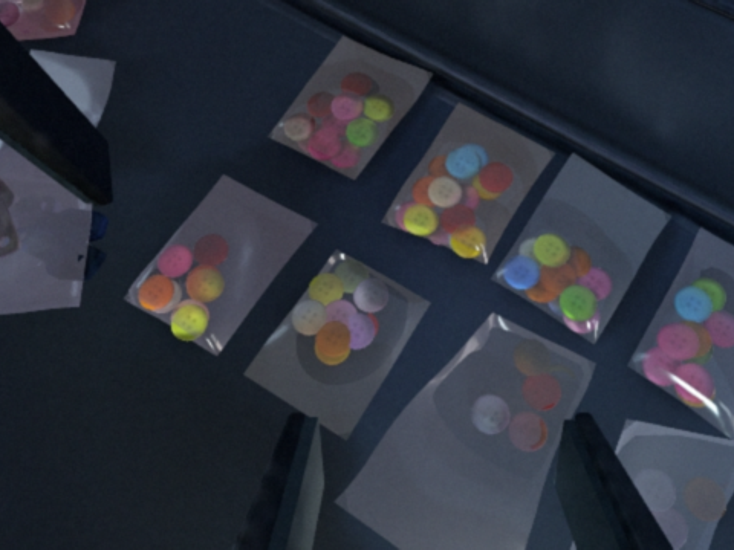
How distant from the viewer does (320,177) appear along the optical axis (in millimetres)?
235

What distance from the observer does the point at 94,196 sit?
0.455 ft

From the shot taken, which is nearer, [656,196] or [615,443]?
[615,443]

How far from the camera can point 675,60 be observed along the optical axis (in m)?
0.168

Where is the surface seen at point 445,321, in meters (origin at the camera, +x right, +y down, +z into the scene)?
(0.033, 0.020, 0.207)

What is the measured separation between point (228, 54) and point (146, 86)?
0.145ft

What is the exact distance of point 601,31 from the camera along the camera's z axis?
178mm

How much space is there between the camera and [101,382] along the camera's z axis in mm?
214

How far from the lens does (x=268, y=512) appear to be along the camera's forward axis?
93mm

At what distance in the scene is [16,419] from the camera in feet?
0.698

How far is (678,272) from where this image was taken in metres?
0.203

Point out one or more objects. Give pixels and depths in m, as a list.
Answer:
- button packet (563, 265): 0.200 m
- hardware packet (12, 266): 0.136 m

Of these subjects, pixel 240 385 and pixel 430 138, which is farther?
pixel 430 138

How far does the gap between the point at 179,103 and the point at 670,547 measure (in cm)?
26.2

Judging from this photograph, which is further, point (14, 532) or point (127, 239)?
point (127, 239)

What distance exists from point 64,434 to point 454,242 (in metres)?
0.175

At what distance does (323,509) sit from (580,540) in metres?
0.111

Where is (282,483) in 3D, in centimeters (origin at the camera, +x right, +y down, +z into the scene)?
(-1.6, 4.1, 9.9)
